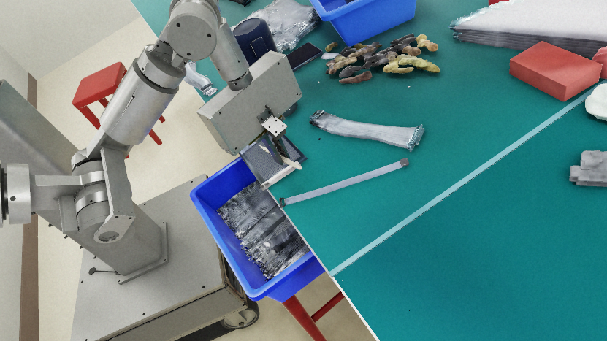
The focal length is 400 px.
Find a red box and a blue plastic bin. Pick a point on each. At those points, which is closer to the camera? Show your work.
Red box: pixel (535, 70), depth ≈ 70.7 cm
Blue plastic bin: pixel (352, 27), depth ≈ 97.3 cm
Comparison: 70.7 < 97.3
Answer: red box
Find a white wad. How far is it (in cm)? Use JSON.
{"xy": [605, 105], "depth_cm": 62.6}
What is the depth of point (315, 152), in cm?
82.8
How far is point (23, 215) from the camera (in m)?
0.568
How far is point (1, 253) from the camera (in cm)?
204.0
